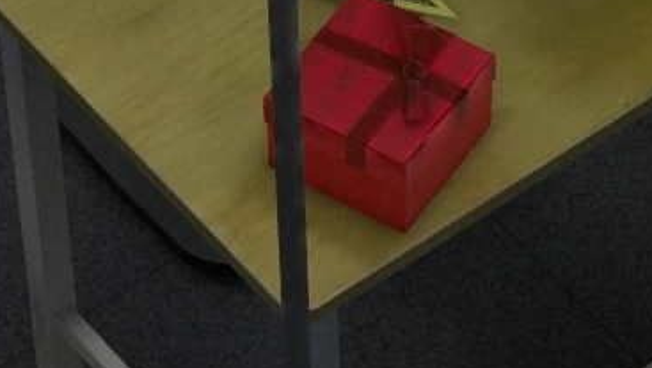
Q1. What's the distance to the red gift box lid at (372, 104) from the camera position?
A1. Its depth is about 14.2 ft.

Q2. Distance, pixel (482, 301) to pixel (365, 121)?
A2. Approximately 3.1 ft.

Q3. Estimate the distance from the camera to pixel (95, 363).
A3. About 16.4 ft.

Q4. Find the difference in distance from the camera, pixel (482, 301) versus pixel (365, 121).
A4. I'd say 3.0 ft.

Q5. Need depth of pixel (237, 280) from the camera.
A5. The depth is 17.3 ft.

Q6. For the log: distance between pixel (118, 189) and the red gift box lid at (372, 104)?
A6. Around 3.4 ft.

